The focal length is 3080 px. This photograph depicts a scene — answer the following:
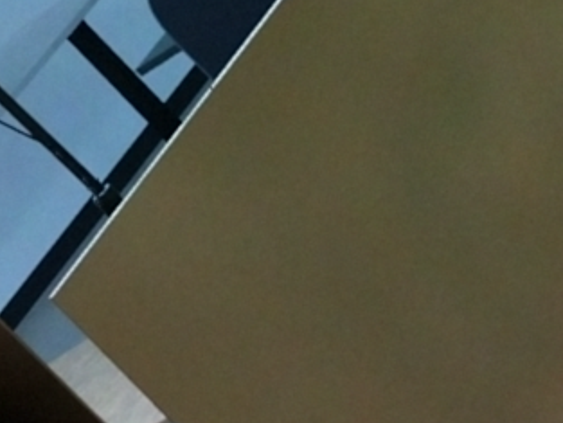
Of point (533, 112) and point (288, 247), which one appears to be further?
point (533, 112)

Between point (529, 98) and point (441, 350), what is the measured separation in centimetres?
40.5

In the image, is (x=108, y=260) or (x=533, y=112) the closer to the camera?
(x=108, y=260)

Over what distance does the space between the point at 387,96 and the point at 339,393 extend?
41.1cm

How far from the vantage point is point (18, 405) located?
3.49m

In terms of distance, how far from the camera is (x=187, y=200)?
3.58m

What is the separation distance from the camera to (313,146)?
3.72 m

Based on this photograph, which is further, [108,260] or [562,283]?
[562,283]

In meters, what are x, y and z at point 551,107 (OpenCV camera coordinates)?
(0.349, -0.135, 3.980)

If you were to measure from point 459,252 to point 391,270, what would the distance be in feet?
0.39

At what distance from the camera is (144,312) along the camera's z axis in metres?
3.49

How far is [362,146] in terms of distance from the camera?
3769mm

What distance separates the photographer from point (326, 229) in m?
3.69

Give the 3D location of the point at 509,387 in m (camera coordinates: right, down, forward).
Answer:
(0.280, 0.216, 3.787)

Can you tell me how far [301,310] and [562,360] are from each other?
1.322 ft

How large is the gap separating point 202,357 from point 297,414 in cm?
14.1

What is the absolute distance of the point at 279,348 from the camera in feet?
11.79

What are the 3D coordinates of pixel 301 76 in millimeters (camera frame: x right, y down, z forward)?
(24, -164, 3746)

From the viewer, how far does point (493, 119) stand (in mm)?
3915

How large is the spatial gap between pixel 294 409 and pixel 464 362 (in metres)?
0.28

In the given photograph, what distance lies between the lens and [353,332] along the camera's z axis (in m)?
3.67
